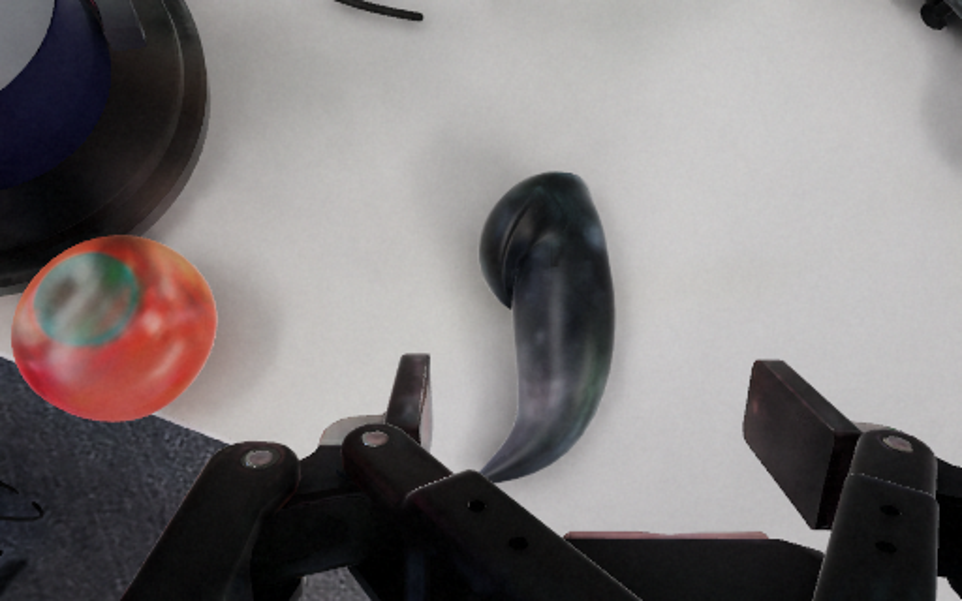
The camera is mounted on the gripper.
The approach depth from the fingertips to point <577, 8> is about 20.0cm.
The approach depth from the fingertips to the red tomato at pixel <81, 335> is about 3.6cm.
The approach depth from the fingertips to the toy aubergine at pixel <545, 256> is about 8.7cm.
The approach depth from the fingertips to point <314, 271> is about 10.4cm.
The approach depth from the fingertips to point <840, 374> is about 13.1cm.
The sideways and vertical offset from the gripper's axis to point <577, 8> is 2.7cm right and 10.5cm up.
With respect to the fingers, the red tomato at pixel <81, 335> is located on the left.
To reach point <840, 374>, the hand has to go right.
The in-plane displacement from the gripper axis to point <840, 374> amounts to 14.9cm right and 6.2cm down.
